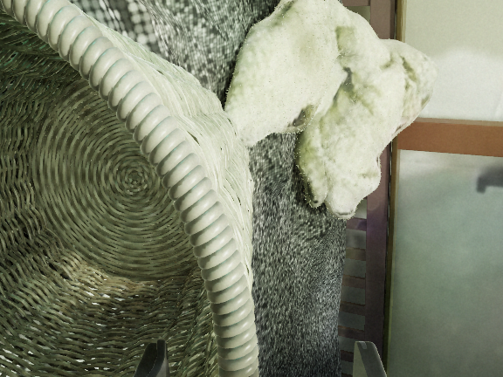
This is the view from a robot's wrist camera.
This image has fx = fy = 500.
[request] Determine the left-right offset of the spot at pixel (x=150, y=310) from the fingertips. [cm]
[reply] 9.0 cm to the left or so.
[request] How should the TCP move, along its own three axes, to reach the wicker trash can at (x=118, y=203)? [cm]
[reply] You'd move 12.3 cm to the left, 2.0 cm down and 25.1 cm forward.
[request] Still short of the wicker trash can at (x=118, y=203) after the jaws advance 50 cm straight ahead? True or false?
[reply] False
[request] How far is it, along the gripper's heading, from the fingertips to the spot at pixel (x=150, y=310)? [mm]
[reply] Close to 206 mm.
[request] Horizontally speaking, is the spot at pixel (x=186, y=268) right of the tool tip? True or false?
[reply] False
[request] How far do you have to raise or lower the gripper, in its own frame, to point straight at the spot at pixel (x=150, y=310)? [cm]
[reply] For the arm to point straight at the spot at pixel (x=150, y=310), its up/down shift in gripper coordinates is 9.5 cm down.
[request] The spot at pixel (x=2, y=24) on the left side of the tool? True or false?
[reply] True
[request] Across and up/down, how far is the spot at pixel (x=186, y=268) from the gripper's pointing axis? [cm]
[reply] In the gripper's frame, pointing the fingers straight at the spot at pixel (x=186, y=268) calls for a shift of 6.7 cm to the left and 7.5 cm down.
